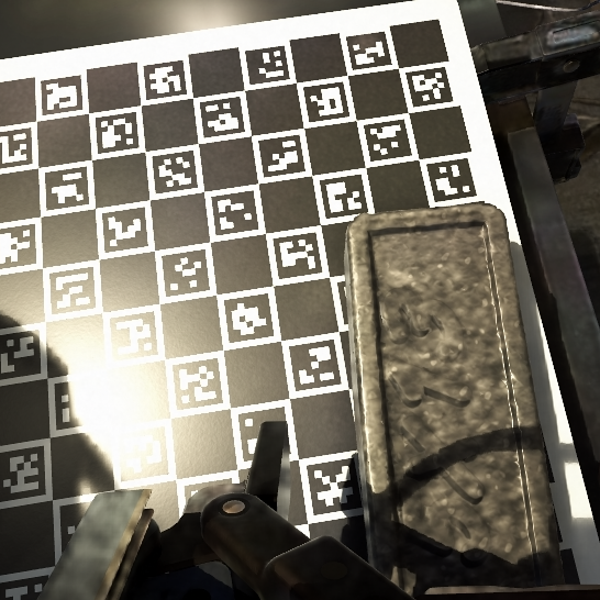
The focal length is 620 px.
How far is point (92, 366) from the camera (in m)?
0.210
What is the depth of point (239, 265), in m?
0.218
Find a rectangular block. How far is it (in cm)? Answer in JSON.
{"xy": [477, 401], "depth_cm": 17.7}
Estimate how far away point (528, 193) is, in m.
0.273
